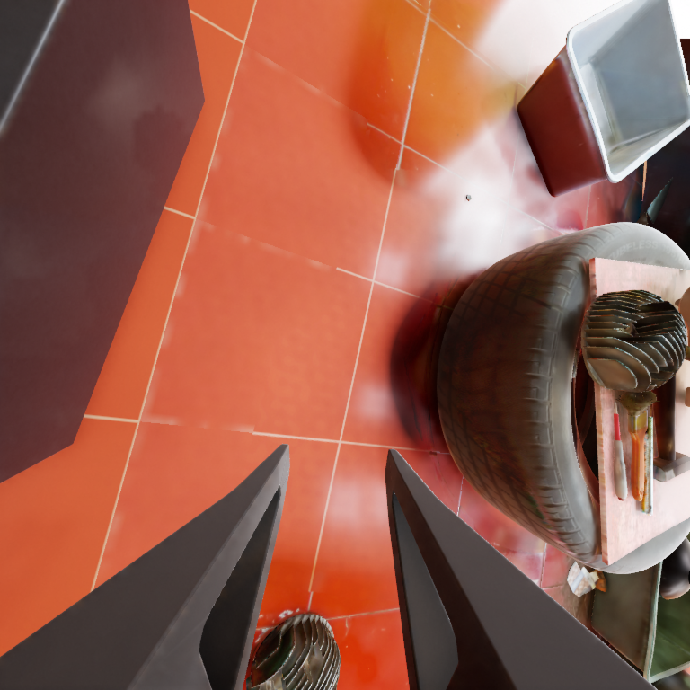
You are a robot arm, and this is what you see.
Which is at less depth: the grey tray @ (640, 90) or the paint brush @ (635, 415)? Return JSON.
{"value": "paint brush"}
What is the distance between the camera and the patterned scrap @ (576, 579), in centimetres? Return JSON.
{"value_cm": 68.4}
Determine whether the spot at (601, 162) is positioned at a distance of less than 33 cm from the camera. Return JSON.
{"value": false}
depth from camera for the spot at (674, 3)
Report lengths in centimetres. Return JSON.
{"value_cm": 93.8}
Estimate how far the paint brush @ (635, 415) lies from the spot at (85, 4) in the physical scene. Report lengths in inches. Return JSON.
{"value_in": 26.4}
